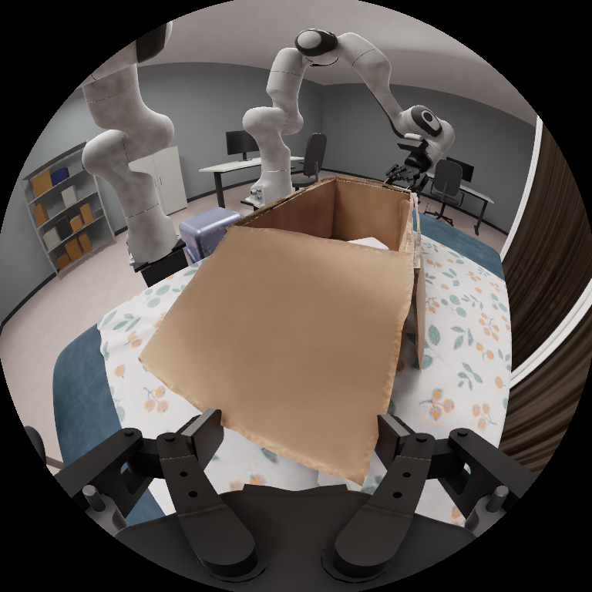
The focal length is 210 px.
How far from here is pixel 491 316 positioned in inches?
12.87

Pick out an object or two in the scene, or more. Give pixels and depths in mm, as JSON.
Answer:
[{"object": "cardboard box", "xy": [277, 312], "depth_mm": 142}]

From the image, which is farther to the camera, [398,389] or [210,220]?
[210,220]

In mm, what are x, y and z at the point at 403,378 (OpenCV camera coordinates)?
(151, 117, 251)

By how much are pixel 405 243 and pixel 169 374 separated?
0.800 feet

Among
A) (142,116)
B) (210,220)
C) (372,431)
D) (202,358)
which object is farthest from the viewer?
(210,220)

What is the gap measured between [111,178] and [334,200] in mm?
565

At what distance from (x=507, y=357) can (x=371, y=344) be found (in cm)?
40.6

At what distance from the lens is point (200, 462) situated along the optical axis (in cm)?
6.6

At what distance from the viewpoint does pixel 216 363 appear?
0.410 feet

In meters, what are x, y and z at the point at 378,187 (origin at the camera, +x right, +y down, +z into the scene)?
(0.188, -0.246, 0.404)

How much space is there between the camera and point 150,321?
1.056ft

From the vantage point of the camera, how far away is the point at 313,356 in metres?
0.118

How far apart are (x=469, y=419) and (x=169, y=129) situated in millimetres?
808

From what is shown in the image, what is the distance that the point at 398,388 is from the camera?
240 mm

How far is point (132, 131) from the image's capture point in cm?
24.0

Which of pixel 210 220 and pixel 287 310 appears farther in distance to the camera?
pixel 210 220

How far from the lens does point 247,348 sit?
128 mm
